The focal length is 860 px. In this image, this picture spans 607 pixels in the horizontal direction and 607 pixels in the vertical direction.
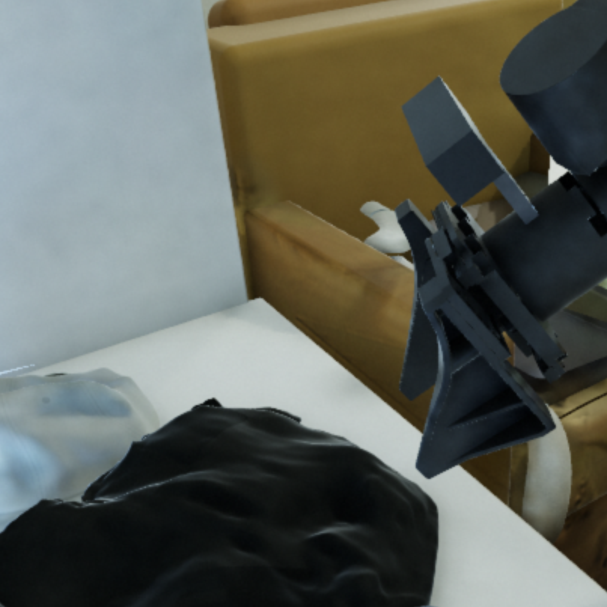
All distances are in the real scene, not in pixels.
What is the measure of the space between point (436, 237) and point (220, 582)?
247mm

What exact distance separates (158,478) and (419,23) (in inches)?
43.56

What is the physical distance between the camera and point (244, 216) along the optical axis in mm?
1463

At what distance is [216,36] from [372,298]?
553 mm

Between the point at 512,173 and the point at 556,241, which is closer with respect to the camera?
the point at 556,241

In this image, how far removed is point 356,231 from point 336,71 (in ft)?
0.953

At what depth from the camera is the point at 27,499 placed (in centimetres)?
64.1

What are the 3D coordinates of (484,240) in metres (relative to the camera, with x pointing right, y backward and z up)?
(0.094, -0.437, 0.033)

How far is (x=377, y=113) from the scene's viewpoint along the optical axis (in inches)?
59.06

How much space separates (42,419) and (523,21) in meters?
1.257

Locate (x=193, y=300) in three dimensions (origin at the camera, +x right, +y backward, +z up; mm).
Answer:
(-114, -917, 3)

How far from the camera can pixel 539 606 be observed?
53.5cm

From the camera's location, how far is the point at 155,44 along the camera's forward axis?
79.9 centimetres

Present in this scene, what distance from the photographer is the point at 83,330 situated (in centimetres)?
87.3

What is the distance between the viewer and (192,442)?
626 millimetres

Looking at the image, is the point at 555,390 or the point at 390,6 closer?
the point at 555,390

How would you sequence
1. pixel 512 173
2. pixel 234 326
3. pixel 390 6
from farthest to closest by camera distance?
pixel 512 173
pixel 390 6
pixel 234 326

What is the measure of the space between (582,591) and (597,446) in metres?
0.699

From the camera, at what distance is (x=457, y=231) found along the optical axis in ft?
1.389

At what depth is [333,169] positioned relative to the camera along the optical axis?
1499 mm

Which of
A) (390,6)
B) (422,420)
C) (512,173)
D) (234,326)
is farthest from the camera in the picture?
(512,173)

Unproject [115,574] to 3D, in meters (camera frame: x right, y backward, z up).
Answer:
(-0.116, -0.536, -0.168)
